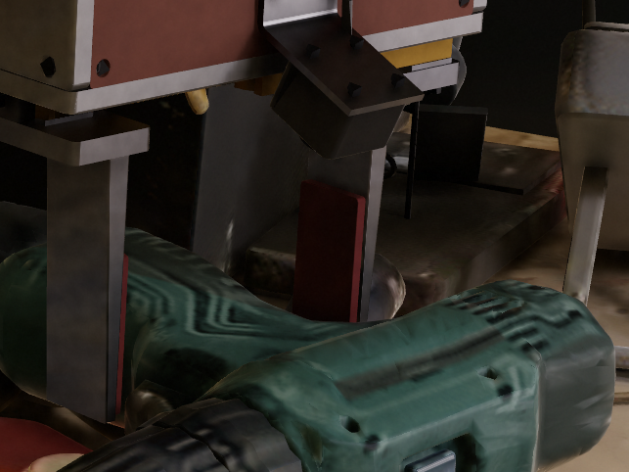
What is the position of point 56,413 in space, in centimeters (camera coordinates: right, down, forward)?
(-7.5, 5.2, 98.8)

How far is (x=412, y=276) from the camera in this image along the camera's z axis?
1085mm

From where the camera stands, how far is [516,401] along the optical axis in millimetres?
864

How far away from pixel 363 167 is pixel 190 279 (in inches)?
2.23

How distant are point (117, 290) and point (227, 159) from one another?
0.24 m

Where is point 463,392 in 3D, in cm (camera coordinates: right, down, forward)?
(3.7, 3.9, 85.5)

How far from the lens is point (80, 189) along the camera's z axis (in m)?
0.84

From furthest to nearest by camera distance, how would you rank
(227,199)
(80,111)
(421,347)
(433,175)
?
(433,175)
(227,199)
(421,347)
(80,111)

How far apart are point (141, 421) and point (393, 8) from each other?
125 mm

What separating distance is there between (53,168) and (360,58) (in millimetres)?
82

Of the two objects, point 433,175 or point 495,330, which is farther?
point 433,175

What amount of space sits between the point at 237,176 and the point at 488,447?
0.26 metres

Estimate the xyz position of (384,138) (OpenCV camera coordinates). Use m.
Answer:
(0.018, -0.024, 0.853)

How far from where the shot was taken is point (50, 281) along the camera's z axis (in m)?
0.86

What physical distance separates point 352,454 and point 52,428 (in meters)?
0.18

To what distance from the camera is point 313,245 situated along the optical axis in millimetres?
925

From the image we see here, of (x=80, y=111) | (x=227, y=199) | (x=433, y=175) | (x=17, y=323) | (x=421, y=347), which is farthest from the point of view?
(x=433, y=175)

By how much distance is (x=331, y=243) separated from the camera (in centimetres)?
92.1

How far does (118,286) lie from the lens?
850 mm

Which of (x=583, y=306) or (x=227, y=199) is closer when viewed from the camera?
(x=583, y=306)

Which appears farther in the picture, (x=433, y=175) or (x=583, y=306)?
(x=433, y=175)

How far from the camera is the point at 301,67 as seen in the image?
2.753ft

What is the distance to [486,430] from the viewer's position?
85.7 cm
